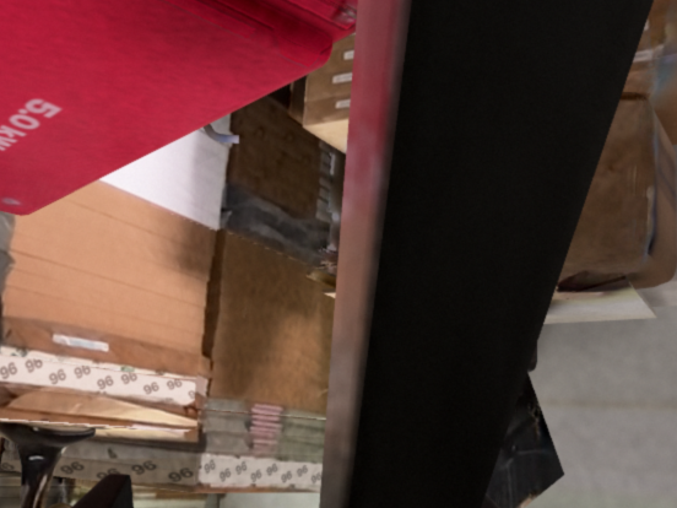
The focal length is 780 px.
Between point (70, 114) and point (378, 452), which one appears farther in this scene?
point (70, 114)

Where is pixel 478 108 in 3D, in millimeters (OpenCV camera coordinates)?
(5, -5, 25)

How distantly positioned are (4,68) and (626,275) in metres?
1.499

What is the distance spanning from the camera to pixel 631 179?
5.093 ft

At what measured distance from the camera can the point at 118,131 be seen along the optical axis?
0.493 m

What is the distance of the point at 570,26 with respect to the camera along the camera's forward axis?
2.3 centimetres

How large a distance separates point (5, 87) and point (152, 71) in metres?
0.098

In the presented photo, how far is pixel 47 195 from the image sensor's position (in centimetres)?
64.2

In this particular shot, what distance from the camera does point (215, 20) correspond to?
35.5cm

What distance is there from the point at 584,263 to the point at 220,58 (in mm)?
1364

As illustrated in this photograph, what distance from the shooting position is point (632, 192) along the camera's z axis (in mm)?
1545

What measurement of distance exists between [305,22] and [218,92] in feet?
0.242

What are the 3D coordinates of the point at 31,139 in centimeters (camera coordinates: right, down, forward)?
(-20.5, -7.7, 51.7)

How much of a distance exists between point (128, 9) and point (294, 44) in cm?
7.9

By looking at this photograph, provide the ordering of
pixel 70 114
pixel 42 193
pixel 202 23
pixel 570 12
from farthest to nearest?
pixel 42 193, pixel 70 114, pixel 202 23, pixel 570 12

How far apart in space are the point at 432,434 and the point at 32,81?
44.2 cm

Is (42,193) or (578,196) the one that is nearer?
(578,196)

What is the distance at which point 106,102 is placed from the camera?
45.1cm

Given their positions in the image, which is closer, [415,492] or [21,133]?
[415,492]

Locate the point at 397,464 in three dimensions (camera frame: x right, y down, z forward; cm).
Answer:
(0.3, 1.0, 3.9)

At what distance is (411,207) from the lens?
0.092 ft

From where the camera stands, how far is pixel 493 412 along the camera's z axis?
0.036 meters

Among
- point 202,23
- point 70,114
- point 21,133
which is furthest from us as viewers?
point 21,133
